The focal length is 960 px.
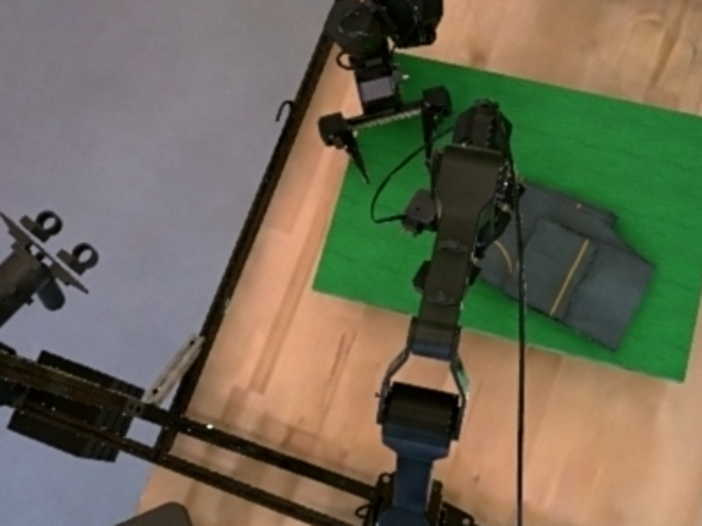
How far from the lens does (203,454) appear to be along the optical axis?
133.5cm

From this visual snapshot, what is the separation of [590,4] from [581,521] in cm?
76.0

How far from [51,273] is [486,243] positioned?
552mm

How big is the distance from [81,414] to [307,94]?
570mm

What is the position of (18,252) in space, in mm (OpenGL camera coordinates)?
(-416, 13, -1205)

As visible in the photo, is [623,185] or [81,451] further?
[81,451]

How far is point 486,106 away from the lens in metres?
1.052

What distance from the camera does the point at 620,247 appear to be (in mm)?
1237

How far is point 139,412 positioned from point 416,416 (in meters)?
0.369

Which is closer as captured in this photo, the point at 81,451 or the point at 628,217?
the point at 628,217

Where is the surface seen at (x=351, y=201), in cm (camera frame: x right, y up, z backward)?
(0.0, 8.4, -130.6)

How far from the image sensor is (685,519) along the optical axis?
1.248 m

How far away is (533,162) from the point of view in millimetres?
1293

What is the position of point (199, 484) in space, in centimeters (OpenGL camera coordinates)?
(-20.9, -30.6, -132.5)

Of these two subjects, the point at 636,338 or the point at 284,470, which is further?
the point at 284,470

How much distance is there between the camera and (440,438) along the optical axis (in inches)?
36.01

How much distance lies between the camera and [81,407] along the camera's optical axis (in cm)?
137.1

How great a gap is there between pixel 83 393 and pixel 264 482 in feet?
1.328

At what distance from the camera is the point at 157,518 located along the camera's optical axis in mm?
1265

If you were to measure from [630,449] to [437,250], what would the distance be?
521 millimetres

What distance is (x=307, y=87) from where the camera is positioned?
144.5 cm
